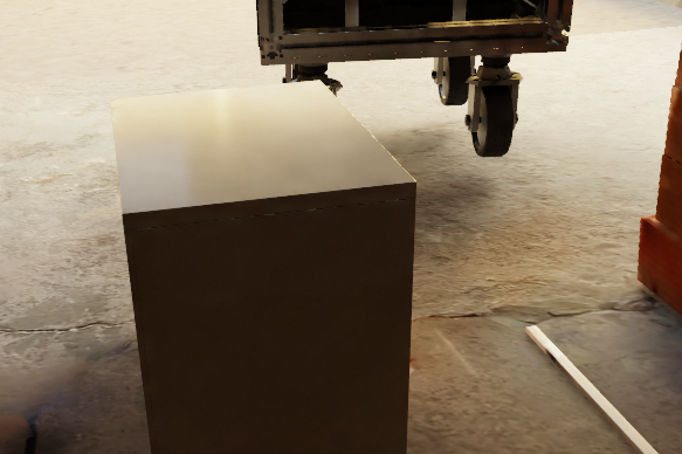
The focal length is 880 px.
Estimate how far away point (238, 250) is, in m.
0.732
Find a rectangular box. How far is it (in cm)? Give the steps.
Pixel: (307, 386)
Edge pixels: (133, 307), (412, 279)
Span in the image = √((412 − 133)² + (307 − 279)²) = 280 px
Real span ≈ 24.4 cm
Depth = focal length × real span ÷ span in the image = 880 × 24.4 ÷ 280 = 76.7 cm
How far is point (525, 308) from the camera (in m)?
1.189
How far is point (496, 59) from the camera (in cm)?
154.5
